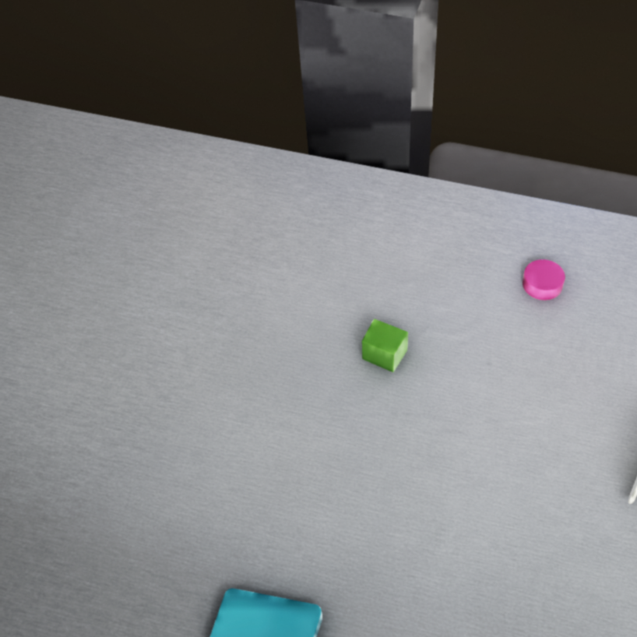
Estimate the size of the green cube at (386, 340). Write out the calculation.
Real size ≈ 3.5 cm
Edge pixels: (376, 365), (393, 325)
Size in pixels = √((393 − 376)² + (365 − 325)²) = 43 px
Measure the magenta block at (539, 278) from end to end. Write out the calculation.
Real size ≈ 3.4 cm
Edge pixels: (524, 274), (562, 285)
Size in pixels = √((562 − 524)² + (285 − 274)²) = 40 px
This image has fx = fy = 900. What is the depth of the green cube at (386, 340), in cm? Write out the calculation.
Distance from the camera = focal length × real size / size in pixels = 900 × 3.5 / 43 = 73.3 cm
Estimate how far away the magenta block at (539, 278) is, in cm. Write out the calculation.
Distance from the camera = focal length × real size / size in pixels = 900 × 3.4 / 40 = 76.5 cm
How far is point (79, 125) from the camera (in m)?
0.890
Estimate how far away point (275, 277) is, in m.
0.779
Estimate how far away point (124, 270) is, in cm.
78.1
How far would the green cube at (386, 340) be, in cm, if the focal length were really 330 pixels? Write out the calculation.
Distance from the camera = focal length × real size / size in pixels = 330 × 3.5 / 43 = 26.9 cm
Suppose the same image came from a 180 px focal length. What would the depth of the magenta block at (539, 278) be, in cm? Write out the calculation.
Distance from the camera = focal length × real size / size in pixels = 180 × 3.4 / 40 = 15.3 cm
